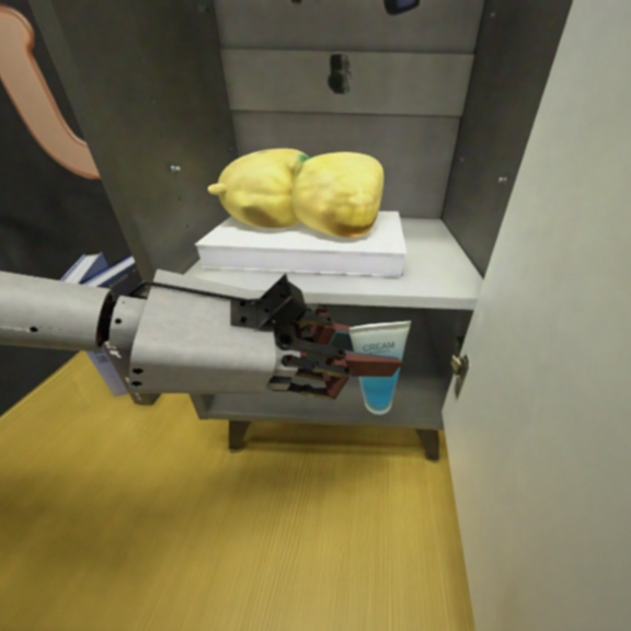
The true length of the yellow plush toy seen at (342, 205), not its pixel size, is 20.3 cm.
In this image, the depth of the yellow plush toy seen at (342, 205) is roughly 33.5 cm.
